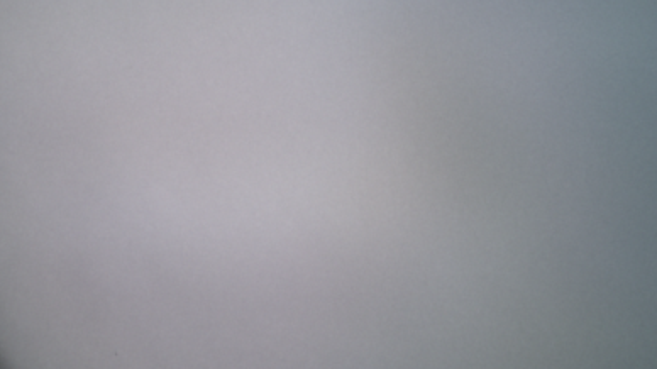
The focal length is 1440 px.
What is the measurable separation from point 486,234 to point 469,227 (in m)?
0.011

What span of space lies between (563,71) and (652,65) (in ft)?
0.161

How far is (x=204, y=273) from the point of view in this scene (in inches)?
37.55

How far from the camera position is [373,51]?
28.74 inches

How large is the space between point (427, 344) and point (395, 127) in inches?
5.07

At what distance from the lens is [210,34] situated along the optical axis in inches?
32.95

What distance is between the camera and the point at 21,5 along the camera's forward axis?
100.8 centimetres

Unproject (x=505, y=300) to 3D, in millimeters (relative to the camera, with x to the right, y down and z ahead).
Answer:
(88, 58, 728)

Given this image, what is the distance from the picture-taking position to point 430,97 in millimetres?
710

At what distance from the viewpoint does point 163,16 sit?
0.869 metres

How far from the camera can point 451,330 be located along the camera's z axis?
771 mm

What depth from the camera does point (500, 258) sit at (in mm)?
718

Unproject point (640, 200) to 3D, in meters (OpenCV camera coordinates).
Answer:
(0.134, 0.007, 0.632)

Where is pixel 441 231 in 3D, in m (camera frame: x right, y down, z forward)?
(0.057, 0.024, 0.745)

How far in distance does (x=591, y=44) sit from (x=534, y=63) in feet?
0.119

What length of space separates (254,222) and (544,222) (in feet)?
0.802

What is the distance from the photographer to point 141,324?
1056 millimetres
